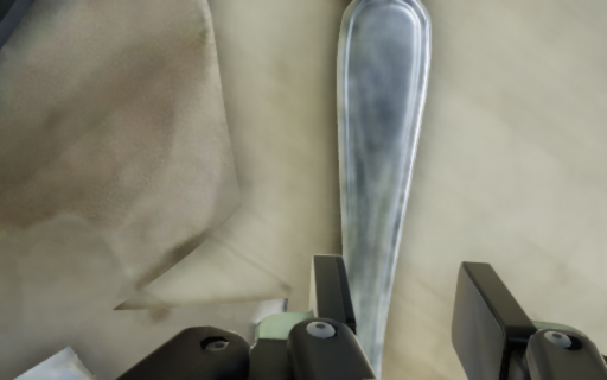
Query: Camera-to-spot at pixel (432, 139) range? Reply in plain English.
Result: That's 18.5 cm.
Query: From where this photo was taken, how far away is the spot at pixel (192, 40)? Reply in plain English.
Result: It's about 17.1 cm away.
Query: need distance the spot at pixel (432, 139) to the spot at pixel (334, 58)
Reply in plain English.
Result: approx 3.4 cm
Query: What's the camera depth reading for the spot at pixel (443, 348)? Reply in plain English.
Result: About 20.1 cm.
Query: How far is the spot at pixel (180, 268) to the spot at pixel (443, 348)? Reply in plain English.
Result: Estimated: 7.9 cm.
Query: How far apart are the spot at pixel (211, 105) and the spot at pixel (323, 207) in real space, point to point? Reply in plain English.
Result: ~4.1 cm
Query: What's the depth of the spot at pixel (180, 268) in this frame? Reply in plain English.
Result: Looks like 19.1 cm.
